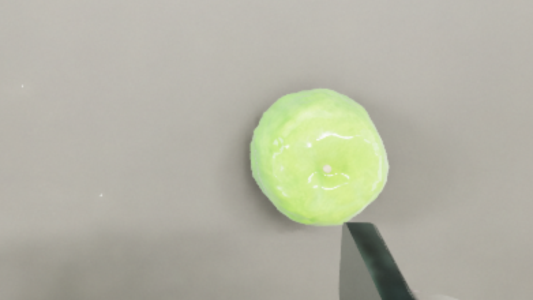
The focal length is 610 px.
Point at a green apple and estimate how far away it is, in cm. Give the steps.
Position in the image: (306, 150)
Edges: (272, 104), (365, 208)
Size in pixels = √((365 − 272)² + (208 − 104)²) = 140 px
True size ≈ 7.5 cm
Depth = focal length × true size / size in pixels = 610 × 7.5 / 140 = 32.7 cm
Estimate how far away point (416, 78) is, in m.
0.38
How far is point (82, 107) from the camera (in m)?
0.39
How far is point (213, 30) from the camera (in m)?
0.38
